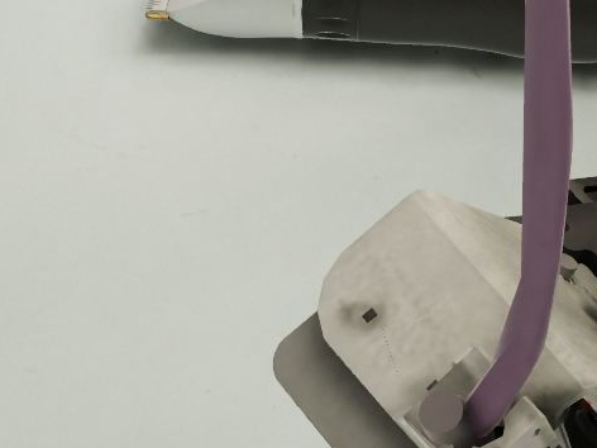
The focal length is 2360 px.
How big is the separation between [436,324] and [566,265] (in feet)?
0.152

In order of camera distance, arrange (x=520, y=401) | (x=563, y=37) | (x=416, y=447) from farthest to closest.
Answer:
1. (x=416, y=447)
2. (x=520, y=401)
3. (x=563, y=37)

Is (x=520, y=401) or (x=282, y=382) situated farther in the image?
(x=282, y=382)

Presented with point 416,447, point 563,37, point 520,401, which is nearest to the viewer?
point 563,37

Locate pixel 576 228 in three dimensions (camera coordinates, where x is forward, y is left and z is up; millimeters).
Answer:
(491, -58, -1)

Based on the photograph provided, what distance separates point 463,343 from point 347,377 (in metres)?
0.024

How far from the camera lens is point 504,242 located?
46.4 centimetres

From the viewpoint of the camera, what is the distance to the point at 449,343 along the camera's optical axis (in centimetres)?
43.7

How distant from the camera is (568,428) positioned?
0.566 metres

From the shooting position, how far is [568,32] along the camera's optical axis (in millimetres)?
360

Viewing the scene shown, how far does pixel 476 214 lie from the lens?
1.529 ft

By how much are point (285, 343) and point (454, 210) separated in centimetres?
4.2

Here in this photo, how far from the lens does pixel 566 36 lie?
35.9cm

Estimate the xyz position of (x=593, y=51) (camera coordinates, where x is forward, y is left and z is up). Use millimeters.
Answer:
(853, -107, 63)

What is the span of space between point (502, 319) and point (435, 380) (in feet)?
0.055

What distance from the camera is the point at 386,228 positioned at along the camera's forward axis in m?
0.451

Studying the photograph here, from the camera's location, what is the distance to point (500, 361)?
39.2 centimetres

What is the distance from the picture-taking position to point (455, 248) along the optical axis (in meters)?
0.445

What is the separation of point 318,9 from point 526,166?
0.487 meters

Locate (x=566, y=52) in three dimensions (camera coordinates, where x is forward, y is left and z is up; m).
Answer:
(0.359, -0.041, 0.026)

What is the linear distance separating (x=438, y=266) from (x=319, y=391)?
1.29 inches

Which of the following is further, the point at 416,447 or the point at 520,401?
the point at 416,447
